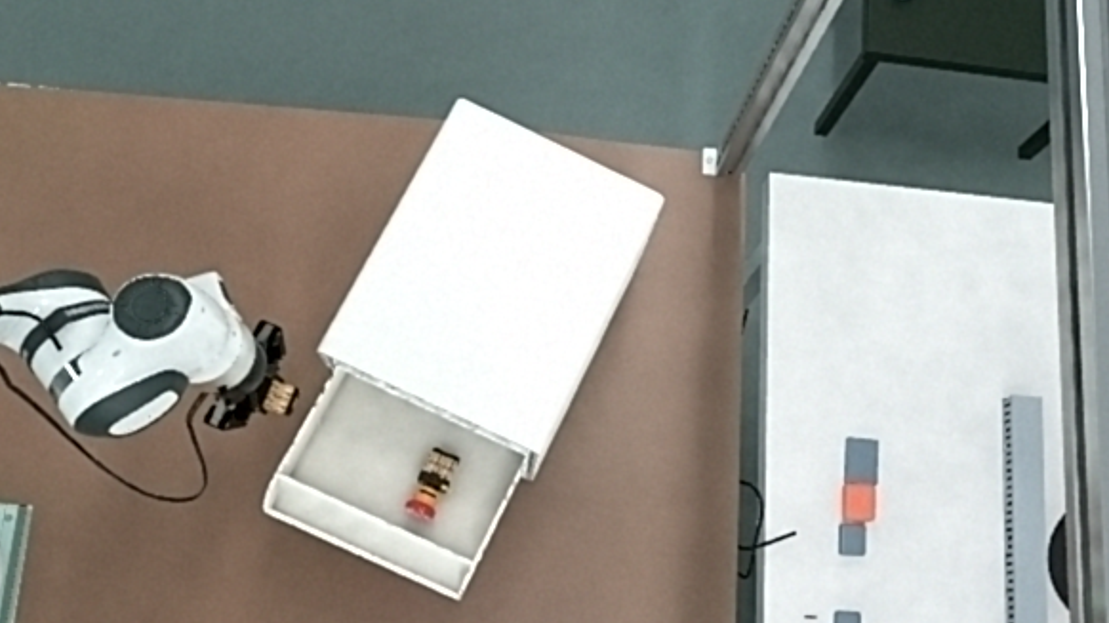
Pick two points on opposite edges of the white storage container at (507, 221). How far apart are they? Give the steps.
Physical size ≈ 56.1 cm
Opposite edges: (357, 554), (556, 144)
Apparent size = √((556 − 357)² + (554 − 144)²) = 456 px
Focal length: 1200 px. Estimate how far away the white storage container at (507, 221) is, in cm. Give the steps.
Depth = focal length × physical size / apparent size = 1200 × 56.1 / 456 = 147.6 cm
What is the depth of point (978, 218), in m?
1.92
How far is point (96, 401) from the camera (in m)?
1.16
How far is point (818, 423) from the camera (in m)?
1.79
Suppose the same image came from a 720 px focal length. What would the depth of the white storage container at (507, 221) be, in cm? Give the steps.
Depth = focal length × physical size / apparent size = 720 × 56.1 / 456 = 88.6 cm
